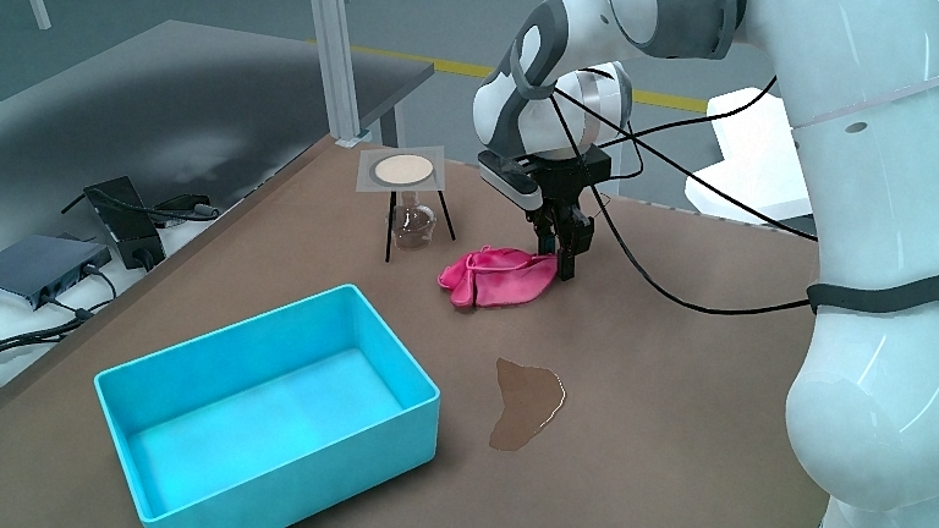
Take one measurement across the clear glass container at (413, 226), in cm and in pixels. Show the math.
Actual size ≈ 6.8 cm
Edges: (413, 206), (413, 251)
Size in the image = 251 - 206 = 45 px
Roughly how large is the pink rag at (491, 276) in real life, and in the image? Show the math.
Actual size ≈ 16.4 cm
Edges: (437, 276), (553, 276)
Size in the image = 553 - 437 = 116 px
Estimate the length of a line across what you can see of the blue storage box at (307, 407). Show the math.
Actual size ≈ 33.7 cm
Edges: (124, 474), (420, 367)
Size in the image = √((420 - 124)² + (474 - 367)²) = 315 px
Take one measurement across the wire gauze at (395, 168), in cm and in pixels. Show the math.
Actual size ≈ 12.5 cm
Edges: (358, 169), (443, 168)
Size in the image = √((443 - 358)² + (169 - 168)²) = 85 px
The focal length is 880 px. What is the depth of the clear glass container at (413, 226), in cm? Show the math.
Distance from the camera = focal length · actual size / size in the image = 880 · 6.8 / 45 = 133.0 cm
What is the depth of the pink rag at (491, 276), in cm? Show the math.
Distance from the camera = focal length · actual size / size in the image = 880 · 16.4 / 116 = 124.4 cm
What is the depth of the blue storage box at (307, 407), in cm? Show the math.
Distance from the camera = focal length · actual size / size in the image = 880 · 33.7 / 315 = 94.1 cm
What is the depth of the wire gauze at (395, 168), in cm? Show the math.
Distance from the camera = focal length · actual size / size in the image = 880 · 12.5 / 85 = 129.4 cm
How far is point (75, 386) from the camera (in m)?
1.11
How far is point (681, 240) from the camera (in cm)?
131.8
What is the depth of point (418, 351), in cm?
113.7
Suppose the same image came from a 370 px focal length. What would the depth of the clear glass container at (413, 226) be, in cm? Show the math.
Distance from the camera = focal length · actual size / size in the image = 370 · 6.8 / 45 = 55.9 cm
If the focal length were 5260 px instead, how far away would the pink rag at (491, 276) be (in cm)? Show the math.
Distance from the camera = focal length · actual size / size in the image = 5260 · 16.4 / 116 = 743.7 cm
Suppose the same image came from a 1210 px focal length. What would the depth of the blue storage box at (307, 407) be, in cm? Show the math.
Distance from the camera = focal length · actual size / size in the image = 1210 · 33.7 / 315 = 129.5 cm
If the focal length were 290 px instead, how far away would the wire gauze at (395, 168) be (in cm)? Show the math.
Distance from the camera = focal length · actual size / size in the image = 290 · 12.5 / 85 = 42.6 cm
